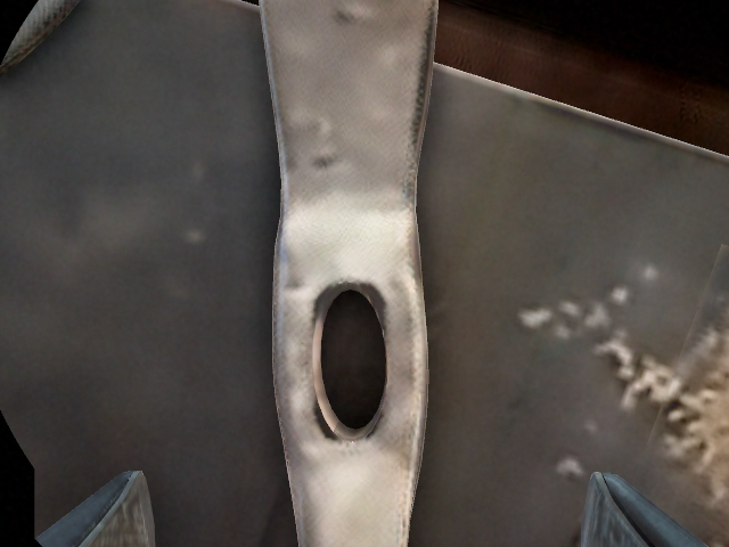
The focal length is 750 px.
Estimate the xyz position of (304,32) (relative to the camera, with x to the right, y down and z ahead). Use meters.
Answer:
(-0.012, -0.050, 0.155)

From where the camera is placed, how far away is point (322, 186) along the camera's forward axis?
0.506 ft

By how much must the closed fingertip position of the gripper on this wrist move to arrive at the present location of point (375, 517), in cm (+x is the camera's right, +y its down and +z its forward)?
(0.2, 1.0, 2.7)

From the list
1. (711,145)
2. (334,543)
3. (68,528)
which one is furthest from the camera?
(711,145)

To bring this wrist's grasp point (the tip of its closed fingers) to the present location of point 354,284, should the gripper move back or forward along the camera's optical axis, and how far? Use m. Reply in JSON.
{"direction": "forward", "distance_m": 0.036}

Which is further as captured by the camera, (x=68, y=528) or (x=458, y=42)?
(x=458, y=42)

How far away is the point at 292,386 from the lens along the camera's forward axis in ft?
0.462

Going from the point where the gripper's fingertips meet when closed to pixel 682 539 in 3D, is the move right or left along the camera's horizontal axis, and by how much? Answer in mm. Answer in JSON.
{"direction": "right", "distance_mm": 38}

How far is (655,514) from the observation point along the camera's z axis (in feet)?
0.311

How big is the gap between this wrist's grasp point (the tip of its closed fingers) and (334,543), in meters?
0.030

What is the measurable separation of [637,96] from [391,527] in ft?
1.079

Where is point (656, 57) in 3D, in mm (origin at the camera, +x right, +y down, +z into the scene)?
(152, -112, 389)

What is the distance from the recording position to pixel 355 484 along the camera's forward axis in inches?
5.44

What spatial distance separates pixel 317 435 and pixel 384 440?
0.041 ft

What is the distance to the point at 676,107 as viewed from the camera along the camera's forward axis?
397mm

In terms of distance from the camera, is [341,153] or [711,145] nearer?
[341,153]

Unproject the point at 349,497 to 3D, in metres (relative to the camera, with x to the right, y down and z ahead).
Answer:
(-0.003, 0.041, 0.138)

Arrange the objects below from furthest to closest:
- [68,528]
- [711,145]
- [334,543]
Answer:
1. [711,145]
2. [334,543]
3. [68,528]

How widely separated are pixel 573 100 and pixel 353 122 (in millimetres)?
276

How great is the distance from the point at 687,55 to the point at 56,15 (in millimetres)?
317

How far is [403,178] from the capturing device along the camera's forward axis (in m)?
0.154

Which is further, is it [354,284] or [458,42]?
[458,42]

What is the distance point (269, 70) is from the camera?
15.5 centimetres

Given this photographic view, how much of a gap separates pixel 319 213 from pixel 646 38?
11.29 inches

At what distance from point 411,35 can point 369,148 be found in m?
0.025

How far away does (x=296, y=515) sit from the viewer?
138 mm

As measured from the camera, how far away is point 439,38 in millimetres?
403
